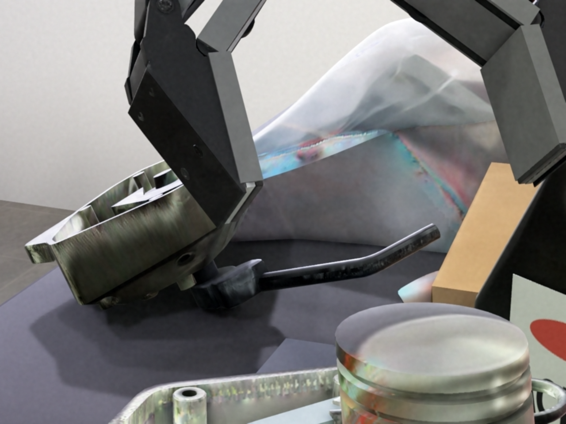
The grey crankcase cover at [147, 232] is farther from the camera than the surface at [234, 122] by 44.9 cm.
Between the surface at [453, 266] and the surface at [398, 361], the one closer to the camera is the surface at [398, 361].
The camera sees the surface at [369, 73] at a depth of 93.0 cm.
Of the surface at [172, 384] and the surface at [328, 272], the camera is closer to the surface at [172, 384].
Relative to the camera, the surface at [110, 251] sits at a depth of 78.0 cm.
The vector from the grey crankcase cover at [147, 232] to the surface at [398, 361] has a length of 48.1 cm.
